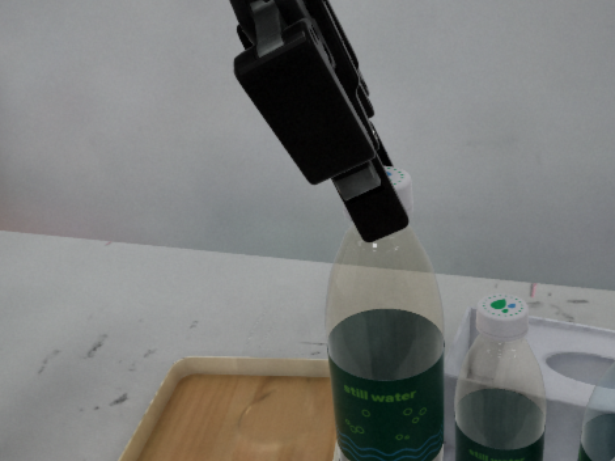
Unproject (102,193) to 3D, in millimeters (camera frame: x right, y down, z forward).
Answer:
(-382, -70, 1150)

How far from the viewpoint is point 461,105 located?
0.84 m

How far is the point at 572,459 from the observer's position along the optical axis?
19.27 inches

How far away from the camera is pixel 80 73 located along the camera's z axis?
1046 mm

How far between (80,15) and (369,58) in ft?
1.58

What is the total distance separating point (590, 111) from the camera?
79.2cm

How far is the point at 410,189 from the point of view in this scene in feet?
0.91

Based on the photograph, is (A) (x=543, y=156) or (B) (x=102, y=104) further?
(B) (x=102, y=104)

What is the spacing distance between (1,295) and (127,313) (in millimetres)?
214

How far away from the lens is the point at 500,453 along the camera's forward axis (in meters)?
0.41

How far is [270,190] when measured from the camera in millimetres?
1016

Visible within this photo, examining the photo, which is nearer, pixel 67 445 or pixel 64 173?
pixel 67 445

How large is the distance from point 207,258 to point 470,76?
0.45m

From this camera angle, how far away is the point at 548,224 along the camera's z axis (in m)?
0.88

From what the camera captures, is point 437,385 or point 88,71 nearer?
point 437,385

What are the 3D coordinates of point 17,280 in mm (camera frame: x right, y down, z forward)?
(-425, 74, 902)

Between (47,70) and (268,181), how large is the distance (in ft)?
1.44
